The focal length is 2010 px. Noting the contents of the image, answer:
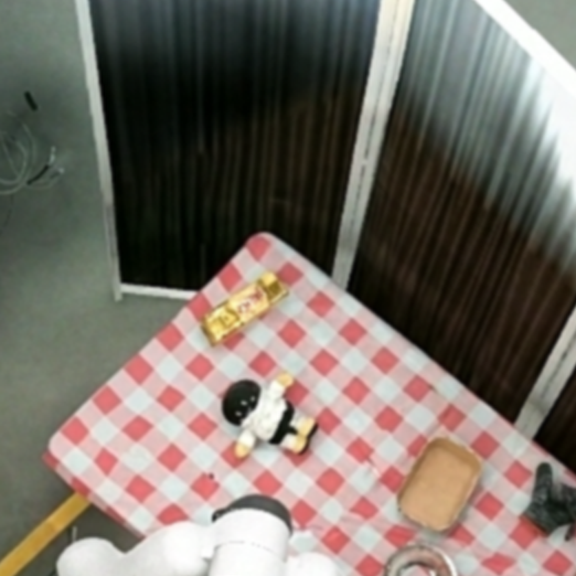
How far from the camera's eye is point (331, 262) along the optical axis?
412.0cm

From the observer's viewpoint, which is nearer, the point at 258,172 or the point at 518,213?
the point at 518,213

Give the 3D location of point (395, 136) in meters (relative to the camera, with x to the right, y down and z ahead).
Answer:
(0.185, -0.260, 3.463)

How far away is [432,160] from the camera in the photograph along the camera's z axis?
11.155 ft

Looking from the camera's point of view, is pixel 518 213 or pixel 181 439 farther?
pixel 181 439

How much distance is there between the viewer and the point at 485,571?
3.59m

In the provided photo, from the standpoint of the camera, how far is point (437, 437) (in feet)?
11.85

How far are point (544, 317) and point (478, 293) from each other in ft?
0.67

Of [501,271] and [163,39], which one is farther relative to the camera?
[501,271]

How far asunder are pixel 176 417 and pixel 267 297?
0.28m

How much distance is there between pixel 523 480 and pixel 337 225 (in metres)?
0.65

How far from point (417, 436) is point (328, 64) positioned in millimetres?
747

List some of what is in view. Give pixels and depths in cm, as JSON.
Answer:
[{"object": "brown paper box", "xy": [426, 501], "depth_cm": 362.0}, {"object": "gold snack pack", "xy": [253, 306], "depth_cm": 369.2}]

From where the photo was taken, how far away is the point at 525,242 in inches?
131.33

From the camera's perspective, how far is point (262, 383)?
3688mm

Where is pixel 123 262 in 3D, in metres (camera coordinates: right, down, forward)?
(-0.346, -0.054, 4.238)

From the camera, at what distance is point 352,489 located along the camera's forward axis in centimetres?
362.9

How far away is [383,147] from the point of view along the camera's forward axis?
3.56 metres
